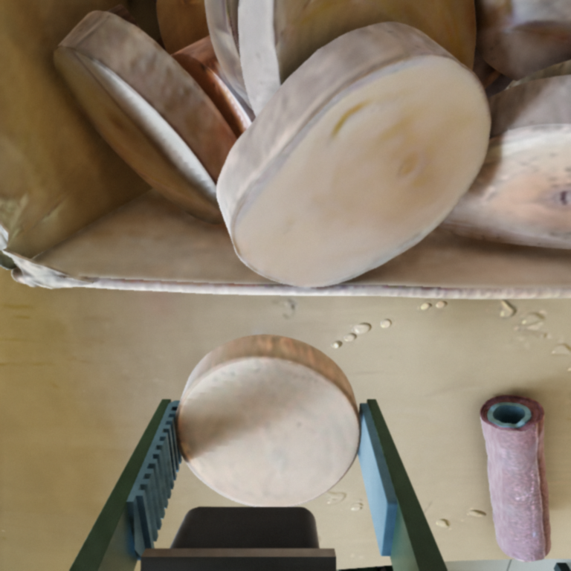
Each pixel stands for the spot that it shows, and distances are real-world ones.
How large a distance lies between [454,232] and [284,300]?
0.09 metres

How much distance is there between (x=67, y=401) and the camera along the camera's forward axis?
24.2 centimetres

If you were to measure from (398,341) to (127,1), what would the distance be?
245 millimetres

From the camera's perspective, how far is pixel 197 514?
0.07 metres

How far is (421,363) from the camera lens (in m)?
0.23

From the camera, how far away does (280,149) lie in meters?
0.09

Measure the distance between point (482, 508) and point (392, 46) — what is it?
30.1 cm

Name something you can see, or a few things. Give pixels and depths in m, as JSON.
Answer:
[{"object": "purple cylinder", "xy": [526, 494], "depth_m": 0.231}, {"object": "wooden disc", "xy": [289, 442], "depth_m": 0.154}]

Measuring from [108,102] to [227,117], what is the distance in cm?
4.3

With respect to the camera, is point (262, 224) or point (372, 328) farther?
point (372, 328)

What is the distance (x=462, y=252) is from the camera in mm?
154

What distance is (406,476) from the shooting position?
4.80 inches

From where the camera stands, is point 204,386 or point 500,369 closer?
point 204,386

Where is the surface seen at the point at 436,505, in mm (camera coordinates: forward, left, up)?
(275, -103, -151)

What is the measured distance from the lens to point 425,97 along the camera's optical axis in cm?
8.8

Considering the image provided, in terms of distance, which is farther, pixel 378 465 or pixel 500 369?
pixel 500 369

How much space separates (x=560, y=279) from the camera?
0.13m

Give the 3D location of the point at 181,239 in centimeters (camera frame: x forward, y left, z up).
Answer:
(16.8, 4.3, 1.9)
